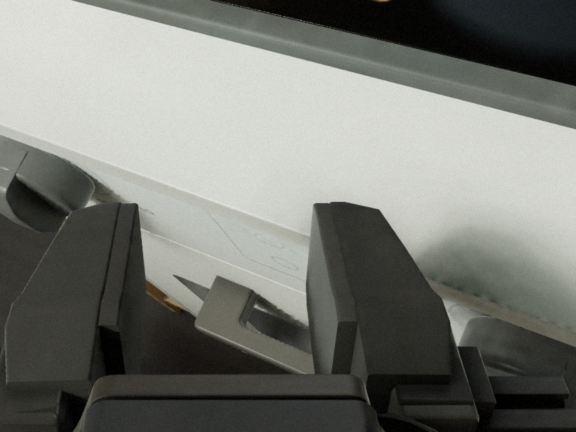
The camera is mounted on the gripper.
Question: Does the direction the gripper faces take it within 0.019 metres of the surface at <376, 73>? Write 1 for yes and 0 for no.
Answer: 0

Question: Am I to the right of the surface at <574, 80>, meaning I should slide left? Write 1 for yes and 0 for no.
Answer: 0

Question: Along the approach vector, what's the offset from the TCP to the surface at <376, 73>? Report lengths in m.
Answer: Around 0.055 metres.

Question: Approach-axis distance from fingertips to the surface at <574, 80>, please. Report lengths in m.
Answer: Around 0.039 metres.

